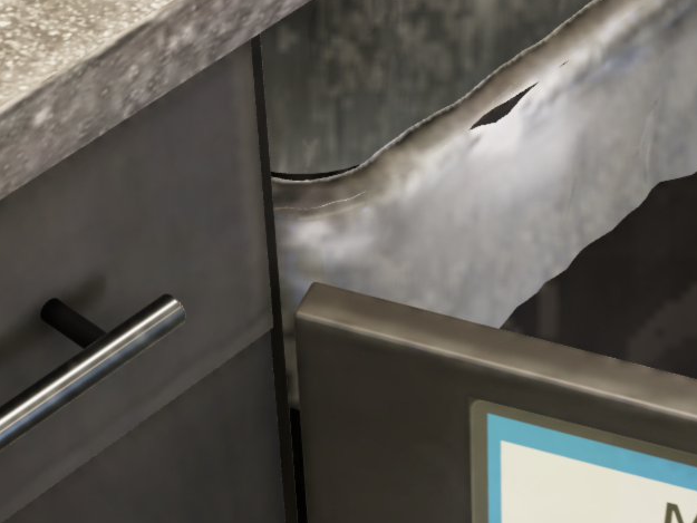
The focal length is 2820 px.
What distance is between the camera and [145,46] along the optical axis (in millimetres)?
914

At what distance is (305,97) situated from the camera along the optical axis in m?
1.665

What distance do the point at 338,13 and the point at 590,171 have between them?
1.310ft

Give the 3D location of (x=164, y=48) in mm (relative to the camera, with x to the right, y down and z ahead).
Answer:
(-60, -69, 921)

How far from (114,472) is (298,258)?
0.502ft

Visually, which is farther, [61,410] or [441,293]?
[441,293]

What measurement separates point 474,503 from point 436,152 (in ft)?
0.518

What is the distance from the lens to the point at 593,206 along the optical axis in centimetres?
128.1

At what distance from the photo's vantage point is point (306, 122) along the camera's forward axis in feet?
5.490

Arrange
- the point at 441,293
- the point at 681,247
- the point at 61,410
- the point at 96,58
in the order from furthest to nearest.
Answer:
the point at 681,247 > the point at 441,293 > the point at 61,410 > the point at 96,58

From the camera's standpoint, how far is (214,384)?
105.9 centimetres

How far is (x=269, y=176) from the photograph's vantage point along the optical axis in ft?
3.469

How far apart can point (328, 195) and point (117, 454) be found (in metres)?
0.165

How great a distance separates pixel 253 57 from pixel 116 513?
17.8cm

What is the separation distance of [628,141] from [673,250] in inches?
5.65

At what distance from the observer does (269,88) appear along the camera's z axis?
164.3cm

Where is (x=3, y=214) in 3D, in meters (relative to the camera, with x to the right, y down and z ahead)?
(-0.112, -0.015, 0.922)

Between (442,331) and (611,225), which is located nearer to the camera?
(442,331)

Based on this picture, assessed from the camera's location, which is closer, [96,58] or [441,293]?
[96,58]

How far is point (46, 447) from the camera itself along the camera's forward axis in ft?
3.273

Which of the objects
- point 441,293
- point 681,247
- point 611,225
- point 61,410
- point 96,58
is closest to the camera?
point 96,58

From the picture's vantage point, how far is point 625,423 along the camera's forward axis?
103.0 cm

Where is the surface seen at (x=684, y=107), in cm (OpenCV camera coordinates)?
(15.4, -7.1, 129.8)
